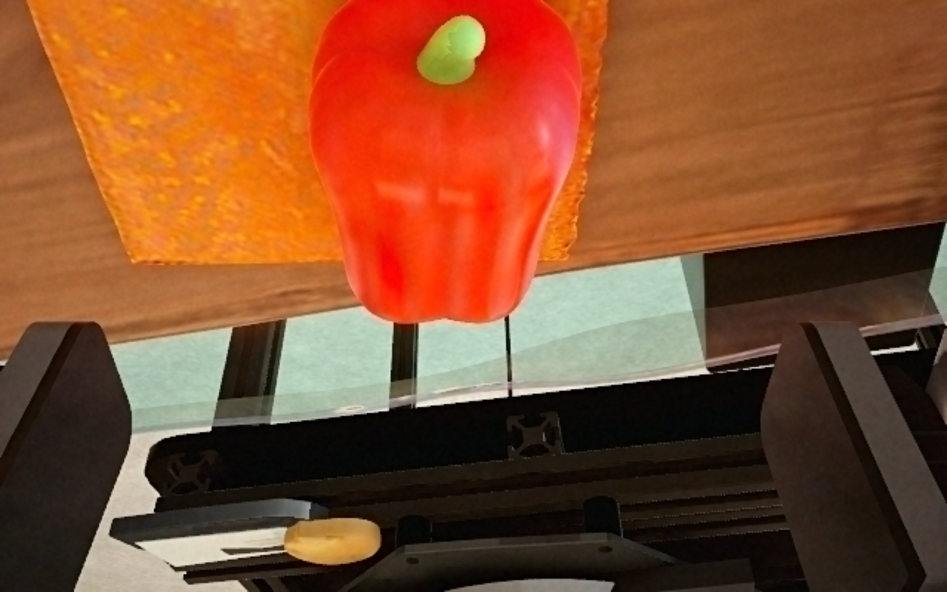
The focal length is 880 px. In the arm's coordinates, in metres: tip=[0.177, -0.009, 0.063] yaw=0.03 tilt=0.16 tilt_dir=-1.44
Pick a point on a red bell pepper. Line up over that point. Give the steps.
Red bell pepper: pixel (441, 111)
Spot straight below the gripper: (447, 183)
Gap right in the picture ~ -0.001 m
Gap up in the picture ~ 0.009 m
Picture right, in the arm's axes = (cos(yaw), sin(yaw)) = (cos(0.03), sin(0.03)) = (1.000, 0.030)
Picture up, in the arm's axes = (-sin(yaw), cos(yaw)) = (-0.030, 1.000)
Move = gap right * picture right + gap up * picture up = -0.001 * (1.000, 0.030) + 0.009 * (-0.030, 1.000) = (-0.001, 0.009) m
New position = tip + move = (0.177, -0.009) + (-0.001, 0.009) = (0.176, 0.000) m
Length of the move = sqrt((-0.001)**2 + 0.009**2) = 0.009 m
Lined up already (within 0.02 m)? 0.009 < 0.02, so yes
